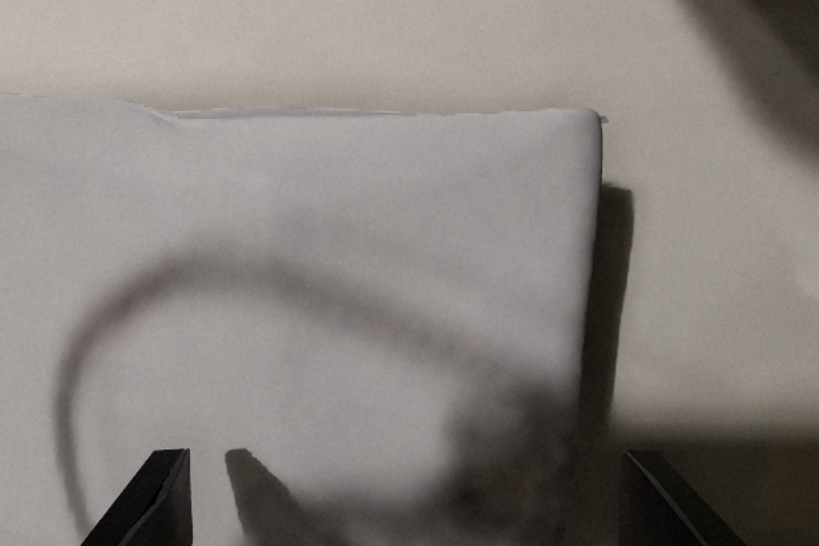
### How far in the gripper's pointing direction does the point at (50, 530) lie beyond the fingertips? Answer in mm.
29 mm.

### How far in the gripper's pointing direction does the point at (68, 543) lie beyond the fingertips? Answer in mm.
28 mm.

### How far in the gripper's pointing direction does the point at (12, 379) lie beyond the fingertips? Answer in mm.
20 mm.

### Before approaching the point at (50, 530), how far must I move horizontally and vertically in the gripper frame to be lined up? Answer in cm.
Left 9.6 cm, down 3.7 cm.

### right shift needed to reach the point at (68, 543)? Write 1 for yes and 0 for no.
0

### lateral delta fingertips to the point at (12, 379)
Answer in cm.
Left 9.7 cm.

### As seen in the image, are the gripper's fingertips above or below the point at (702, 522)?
Above.

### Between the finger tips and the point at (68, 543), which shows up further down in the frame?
The point at (68, 543).

